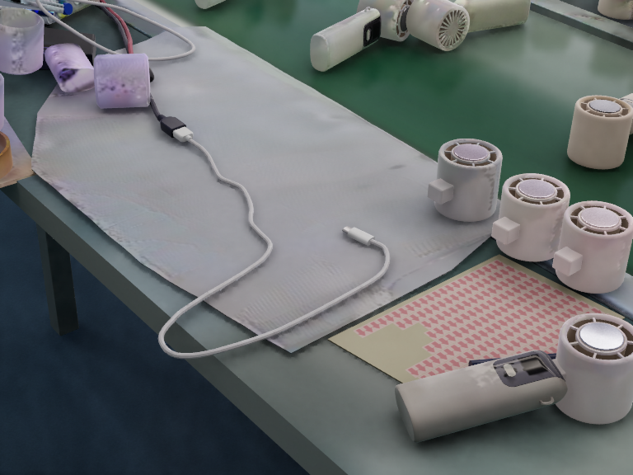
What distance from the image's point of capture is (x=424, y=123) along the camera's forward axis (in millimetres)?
1108

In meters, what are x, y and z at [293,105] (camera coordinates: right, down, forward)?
(-0.024, -0.138, 1.116)

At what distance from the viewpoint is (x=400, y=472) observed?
2.234ft

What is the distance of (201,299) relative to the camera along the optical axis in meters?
0.819

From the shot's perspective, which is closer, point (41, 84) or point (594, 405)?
point (594, 405)

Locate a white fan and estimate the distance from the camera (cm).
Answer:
(364, 27), 123.0 cm

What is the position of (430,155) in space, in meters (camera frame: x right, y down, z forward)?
(0.112, -0.081, 1.049)

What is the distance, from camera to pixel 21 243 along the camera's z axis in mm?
2247

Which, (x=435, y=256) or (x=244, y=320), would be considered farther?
(x=435, y=256)

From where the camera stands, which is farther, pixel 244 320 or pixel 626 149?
pixel 626 149

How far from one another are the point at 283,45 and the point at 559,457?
0.717m

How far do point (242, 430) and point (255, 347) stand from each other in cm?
103.0

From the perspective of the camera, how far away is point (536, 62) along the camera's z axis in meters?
1.248

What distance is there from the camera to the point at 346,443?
702 millimetres

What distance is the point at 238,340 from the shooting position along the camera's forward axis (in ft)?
2.597

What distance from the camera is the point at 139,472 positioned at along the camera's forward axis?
1696 millimetres

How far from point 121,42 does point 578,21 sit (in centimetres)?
56.4

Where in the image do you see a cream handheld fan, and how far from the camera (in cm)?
(589,140), 101.4 cm

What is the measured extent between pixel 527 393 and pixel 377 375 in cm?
11.4
